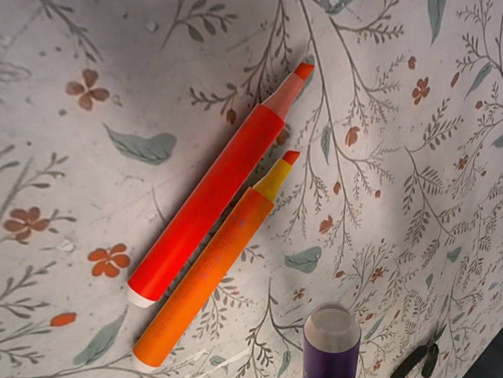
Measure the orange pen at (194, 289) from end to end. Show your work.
True size ≈ 12.2 cm
Edge pixels: (137, 369), (295, 151)
Apparent size = √((295 - 137)² + (369 - 151)²) = 269 px
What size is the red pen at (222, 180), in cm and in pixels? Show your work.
True size ≈ 12.3 cm
Edge pixels: (133, 303), (308, 63)
Apparent size = √((308 - 133)² + (303 - 63)²) = 297 px
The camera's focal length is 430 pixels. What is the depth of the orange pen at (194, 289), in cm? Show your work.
Depth = focal length × true size / apparent size = 430 × 12.2 / 269 = 19.5 cm
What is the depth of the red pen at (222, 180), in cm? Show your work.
Depth = focal length × true size / apparent size = 430 × 12.3 / 297 = 17.8 cm
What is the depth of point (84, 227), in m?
0.162
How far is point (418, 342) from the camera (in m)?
0.487
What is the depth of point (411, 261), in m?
0.375
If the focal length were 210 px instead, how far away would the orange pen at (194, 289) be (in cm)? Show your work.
Depth = focal length × true size / apparent size = 210 × 12.2 / 269 = 9.5 cm
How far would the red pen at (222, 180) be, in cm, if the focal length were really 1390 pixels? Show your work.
Depth = focal length × true size / apparent size = 1390 × 12.3 / 297 = 57.6 cm
